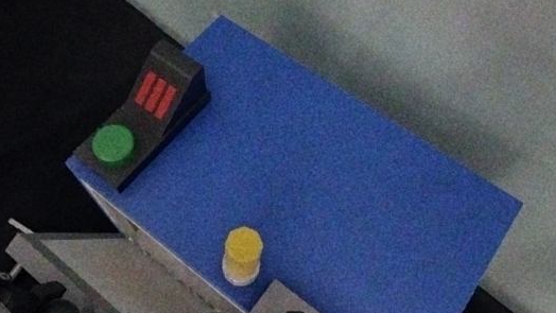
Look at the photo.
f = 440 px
> Could you estimate how far the point at (244, 245) is from the camera? Use centimetres. Reply in plain English.
The point at (244, 245) sits about 19.8 cm away.
> Tell me how far into the scene the point at (453, 59) sits, measured from the camera. Use centimetres. Reply in plain English.
Estimated at 28.7 cm.
> I want to know how far the point at (117, 24) is from the camera. Use centimetres. Reply in plain English.
The camera is 51.6 cm from the point at (117, 24).
> Say the depth of the point at (57, 86). Use centimetres. Reply in plain English.
47.1 cm or so.
> Between the point at (214, 178) and the point at (244, 245), how far is it? Use centimetres. Reply in plain English.
I get 7.3 cm.
> What is the distance between the camera and the point at (242, 134)? Use centimetres. Reply in plain English.
Looks like 27.8 cm.
